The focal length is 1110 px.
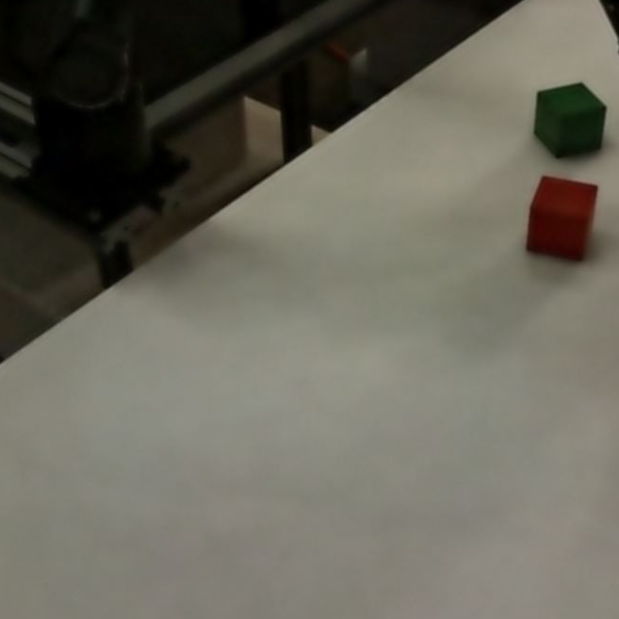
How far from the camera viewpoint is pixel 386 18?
2.24 metres

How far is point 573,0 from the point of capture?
1317 mm

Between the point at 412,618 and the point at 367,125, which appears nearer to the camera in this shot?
the point at 412,618

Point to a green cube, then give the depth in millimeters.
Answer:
(568, 115), 1043 millimeters

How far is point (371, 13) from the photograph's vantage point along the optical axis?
125.7 centimetres

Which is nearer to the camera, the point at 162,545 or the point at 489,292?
the point at 162,545

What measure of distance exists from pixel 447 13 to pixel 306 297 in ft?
4.42

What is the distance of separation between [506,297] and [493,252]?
0.06 m

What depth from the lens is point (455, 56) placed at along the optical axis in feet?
4.04

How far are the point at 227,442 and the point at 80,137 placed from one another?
0.28 m

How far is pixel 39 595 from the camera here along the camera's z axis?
0.73 meters

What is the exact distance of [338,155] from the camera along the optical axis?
1094 mm

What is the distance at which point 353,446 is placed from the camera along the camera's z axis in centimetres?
81.8

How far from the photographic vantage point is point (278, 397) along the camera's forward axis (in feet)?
2.81

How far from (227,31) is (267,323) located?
448 mm

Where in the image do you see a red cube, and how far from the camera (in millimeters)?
[554,222], 941 millimeters

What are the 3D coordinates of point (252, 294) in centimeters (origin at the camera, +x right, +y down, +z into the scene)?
(-4.9, -1.3, 94.6)

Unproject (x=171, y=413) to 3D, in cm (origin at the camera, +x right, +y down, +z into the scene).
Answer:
(-10.4, 7.8, 84.9)

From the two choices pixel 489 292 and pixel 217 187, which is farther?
pixel 217 187
